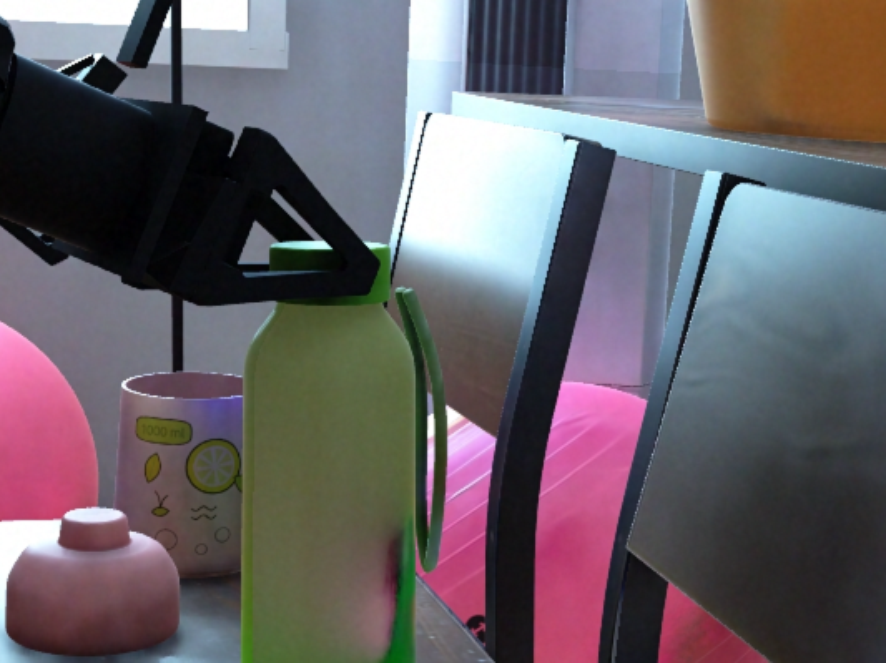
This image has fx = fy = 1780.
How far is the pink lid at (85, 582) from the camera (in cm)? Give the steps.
Actual size ≈ 10.5 cm
Endpoints: (6, 582), (179, 582)
Apparent size = 179 - 6 = 173 px
Distance = focal length * actual size / apparent size = 1780 * 10.5 / 173 = 108.0 cm
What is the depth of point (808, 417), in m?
0.767
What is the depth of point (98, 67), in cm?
123.7
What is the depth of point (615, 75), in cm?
204.8
